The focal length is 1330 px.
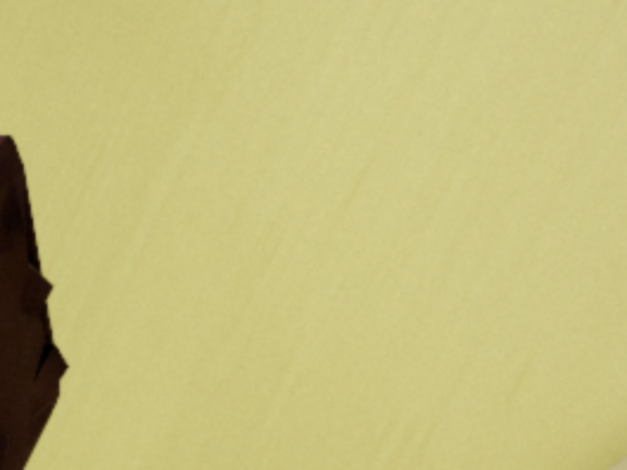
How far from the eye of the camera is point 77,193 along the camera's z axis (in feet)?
1.286

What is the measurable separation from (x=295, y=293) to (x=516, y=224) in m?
0.067

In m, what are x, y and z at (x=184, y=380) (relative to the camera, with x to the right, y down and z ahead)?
(-0.033, 0.037, 0.347)

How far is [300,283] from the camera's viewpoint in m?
0.321

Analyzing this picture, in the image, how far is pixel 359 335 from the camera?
1.000ft

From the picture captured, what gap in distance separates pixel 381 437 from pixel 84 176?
0.138m

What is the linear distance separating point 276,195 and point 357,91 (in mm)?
35

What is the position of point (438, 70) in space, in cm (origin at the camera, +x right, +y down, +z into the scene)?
(2.8, -3.7, 29.9)

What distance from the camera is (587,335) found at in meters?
0.260

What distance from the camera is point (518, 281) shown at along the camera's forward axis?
274 millimetres

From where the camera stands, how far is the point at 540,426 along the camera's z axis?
26.5 centimetres

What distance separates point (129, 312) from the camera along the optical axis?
1.204 feet

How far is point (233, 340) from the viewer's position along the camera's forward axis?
33.5 centimetres

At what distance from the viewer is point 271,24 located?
1.122 ft

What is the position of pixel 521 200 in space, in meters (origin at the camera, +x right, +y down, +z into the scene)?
(0.044, -0.007, 0.277)
